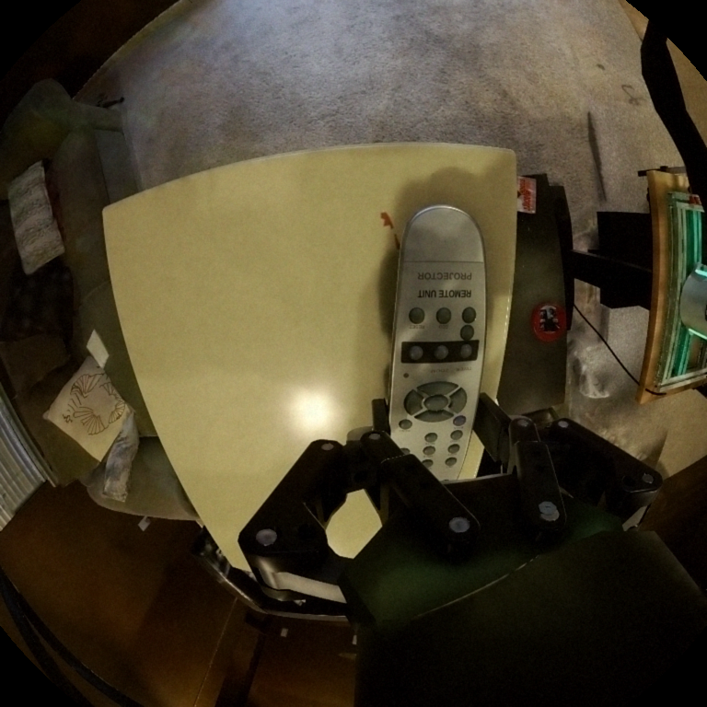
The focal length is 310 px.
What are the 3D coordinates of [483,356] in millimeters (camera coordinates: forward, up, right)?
(133, -1, 60)

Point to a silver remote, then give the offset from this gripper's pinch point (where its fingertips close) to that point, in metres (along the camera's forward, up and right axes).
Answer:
(434,316), offset (-0.042, 0.046, -0.009)

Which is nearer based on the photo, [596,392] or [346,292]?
[346,292]

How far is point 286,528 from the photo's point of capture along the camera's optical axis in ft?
0.234

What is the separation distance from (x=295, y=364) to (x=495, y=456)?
0.118 metres

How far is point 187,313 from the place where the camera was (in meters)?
0.170

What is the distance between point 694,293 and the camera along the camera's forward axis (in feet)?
1.228

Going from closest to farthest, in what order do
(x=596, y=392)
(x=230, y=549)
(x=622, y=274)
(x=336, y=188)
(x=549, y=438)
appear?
(x=549, y=438), (x=336, y=188), (x=230, y=549), (x=622, y=274), (x=596, y=392)

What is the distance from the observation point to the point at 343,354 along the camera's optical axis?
0.548 feet

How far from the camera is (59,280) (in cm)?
95.5

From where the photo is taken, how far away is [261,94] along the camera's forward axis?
967 millimetres

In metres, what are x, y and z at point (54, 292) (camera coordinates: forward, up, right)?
(0.951, 0.292, -1.425)

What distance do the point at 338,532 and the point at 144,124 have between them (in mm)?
1924

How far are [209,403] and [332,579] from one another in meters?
0.165

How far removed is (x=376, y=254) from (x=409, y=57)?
54.28 inches

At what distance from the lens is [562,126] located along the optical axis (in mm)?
849

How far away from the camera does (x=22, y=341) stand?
877 mm

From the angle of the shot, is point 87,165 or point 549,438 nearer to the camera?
point 549,438
